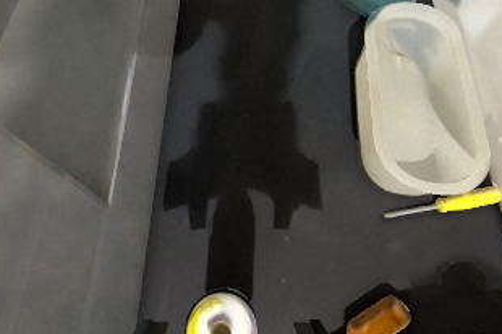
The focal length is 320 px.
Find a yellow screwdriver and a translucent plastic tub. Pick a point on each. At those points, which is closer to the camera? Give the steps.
Yellow screwdriver: pixel (473, 196), depth ≈ 27.3 cm
Translucent plastic tub: pixel (434, 141), depth ≈ 30.9 cm
Comparison: 27.3 < 30.9
Answer: yellow screwdriver
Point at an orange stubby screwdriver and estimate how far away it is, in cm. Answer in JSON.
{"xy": [387, 310], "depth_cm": 22.9}
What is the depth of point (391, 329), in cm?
22.4
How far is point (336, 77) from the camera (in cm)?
34.4
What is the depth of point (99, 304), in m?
0.176
